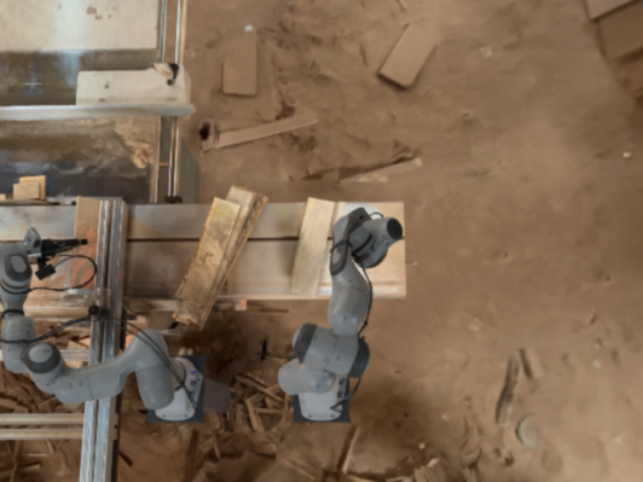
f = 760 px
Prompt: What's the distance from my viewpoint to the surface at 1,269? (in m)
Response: Estimated at 2.56 meters.

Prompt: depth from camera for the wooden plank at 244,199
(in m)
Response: 2.74 meters, roughly.

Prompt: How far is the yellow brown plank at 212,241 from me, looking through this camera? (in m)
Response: It's 2.69 meters away.

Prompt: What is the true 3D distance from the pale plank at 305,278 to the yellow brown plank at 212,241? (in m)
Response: ~0.37 meters

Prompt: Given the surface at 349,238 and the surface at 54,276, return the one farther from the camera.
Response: That would be the surface at 54,276.

